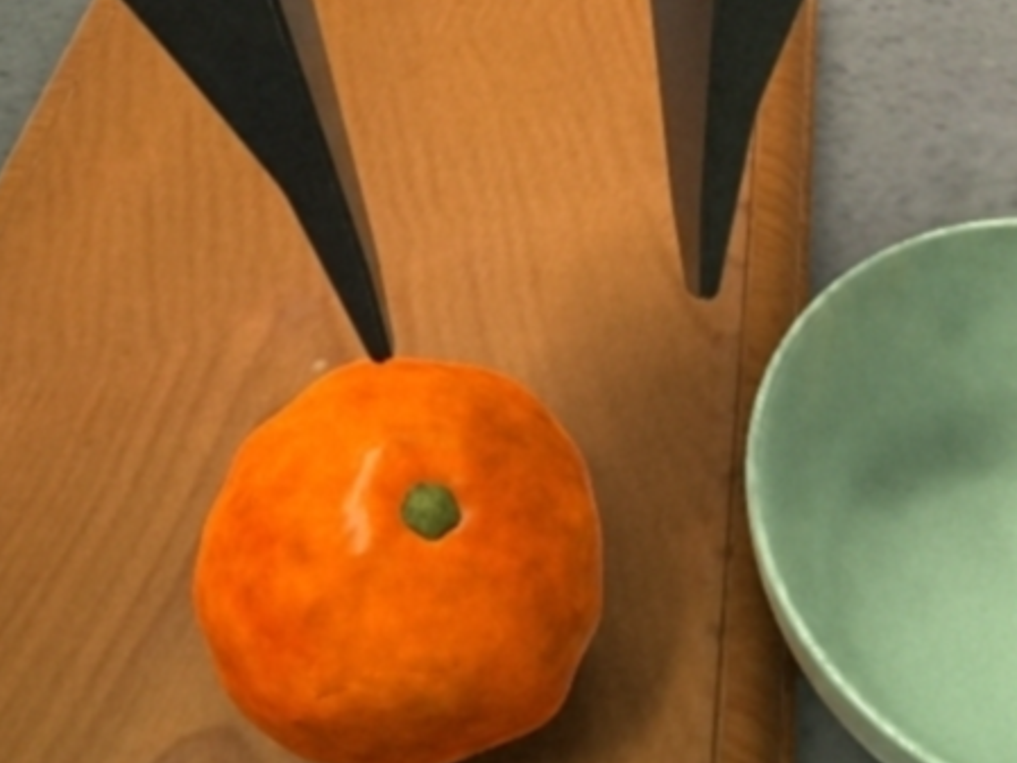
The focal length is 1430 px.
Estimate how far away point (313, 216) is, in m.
0.178
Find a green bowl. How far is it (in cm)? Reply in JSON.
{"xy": [1015, 417], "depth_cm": 34.9}
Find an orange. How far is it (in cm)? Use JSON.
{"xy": [422, 496], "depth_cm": 23.6}
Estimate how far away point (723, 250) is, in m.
0.202
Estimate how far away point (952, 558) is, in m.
0.330
